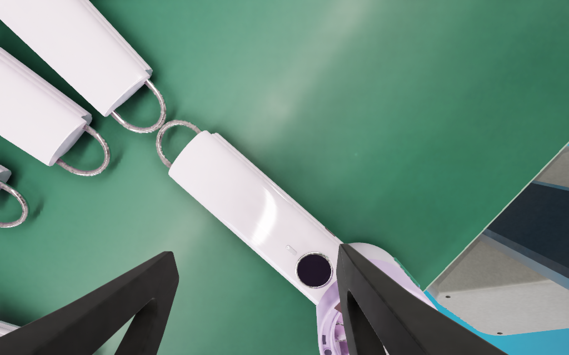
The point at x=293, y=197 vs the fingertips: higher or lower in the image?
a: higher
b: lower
a: higher
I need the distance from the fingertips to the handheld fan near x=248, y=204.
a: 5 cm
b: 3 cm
a: 5 cm
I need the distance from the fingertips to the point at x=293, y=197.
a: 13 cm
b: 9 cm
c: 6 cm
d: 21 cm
b: 9 cm
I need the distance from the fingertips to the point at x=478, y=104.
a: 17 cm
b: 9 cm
a: 17 cm
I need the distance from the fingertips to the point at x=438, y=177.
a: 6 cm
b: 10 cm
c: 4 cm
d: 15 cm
d: 15 cm
